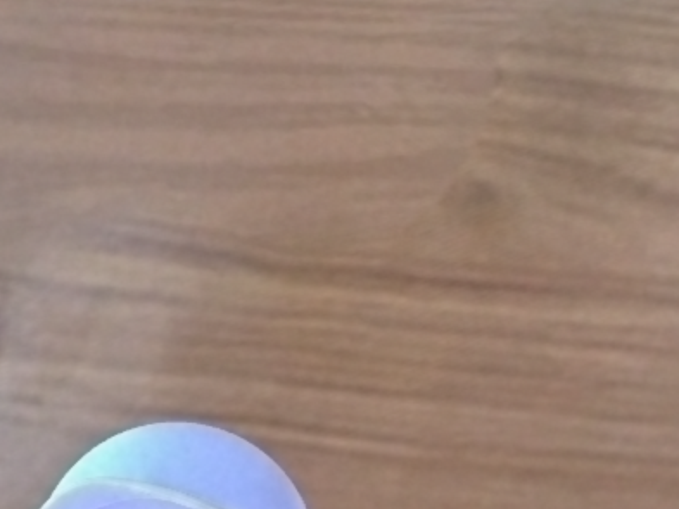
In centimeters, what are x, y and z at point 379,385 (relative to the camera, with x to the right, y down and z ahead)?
(1.0, 3.4, 25.4)

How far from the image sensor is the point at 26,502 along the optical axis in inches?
10.01

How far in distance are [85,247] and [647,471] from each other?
157mm

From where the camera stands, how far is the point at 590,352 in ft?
0.84

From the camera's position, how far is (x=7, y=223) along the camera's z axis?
240 mm

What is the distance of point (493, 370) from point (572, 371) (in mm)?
21

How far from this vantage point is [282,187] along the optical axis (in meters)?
0.24

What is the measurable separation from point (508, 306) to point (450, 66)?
0.06 m

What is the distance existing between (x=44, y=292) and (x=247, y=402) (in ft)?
0.20

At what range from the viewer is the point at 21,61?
23.3 cm

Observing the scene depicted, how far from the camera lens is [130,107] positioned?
237mm

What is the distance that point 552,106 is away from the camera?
24.3 cm

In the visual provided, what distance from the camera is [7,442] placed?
251 mm

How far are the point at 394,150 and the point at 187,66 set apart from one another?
0.183ft

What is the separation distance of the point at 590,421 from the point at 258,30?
13.2cm

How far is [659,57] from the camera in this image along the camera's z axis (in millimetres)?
243

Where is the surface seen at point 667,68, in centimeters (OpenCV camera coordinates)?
(8.1, -4.6, 24.3)

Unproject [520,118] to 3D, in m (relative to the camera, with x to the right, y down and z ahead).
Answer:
(0.045, -0.034, 0.243)
